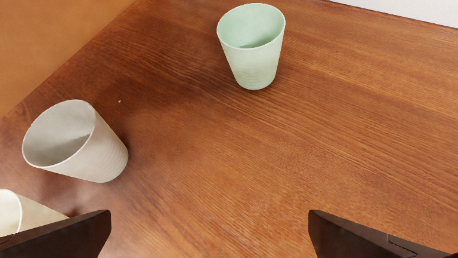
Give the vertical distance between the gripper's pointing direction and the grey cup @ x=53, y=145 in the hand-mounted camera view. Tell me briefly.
Nudge it 0.4 inches up.
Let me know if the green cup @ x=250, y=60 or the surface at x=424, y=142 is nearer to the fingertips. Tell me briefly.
Closest is the green cup @ x=250, y=60.
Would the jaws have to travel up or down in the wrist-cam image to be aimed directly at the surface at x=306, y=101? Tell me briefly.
In the picture, up.
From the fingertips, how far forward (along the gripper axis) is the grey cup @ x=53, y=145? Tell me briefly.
Close to 6.4 inches.
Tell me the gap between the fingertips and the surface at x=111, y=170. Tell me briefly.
Distance is 8.3 inches.
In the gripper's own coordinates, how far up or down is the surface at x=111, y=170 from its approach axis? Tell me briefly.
Move the gripper 0.8 inches down.
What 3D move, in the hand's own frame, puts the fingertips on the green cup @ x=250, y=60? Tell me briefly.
Move 1.3 inches right, 4.1 inches up and 6.6 inches forward.
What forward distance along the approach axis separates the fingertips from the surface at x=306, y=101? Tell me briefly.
The surface at x=306, y=101 is 8.1 inches ahead.
